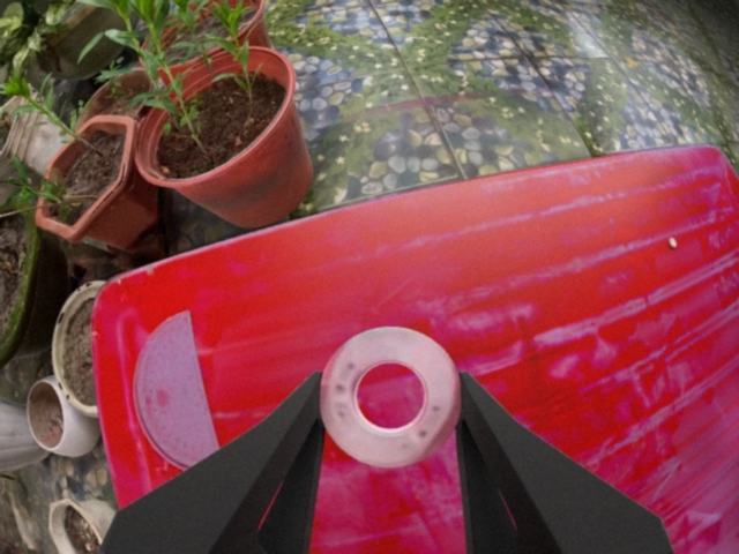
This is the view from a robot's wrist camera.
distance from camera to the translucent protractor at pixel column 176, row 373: 19.9 cm
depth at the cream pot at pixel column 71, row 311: 57.9 cm
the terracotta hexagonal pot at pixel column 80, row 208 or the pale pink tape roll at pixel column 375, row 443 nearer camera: The pale pink tape roll
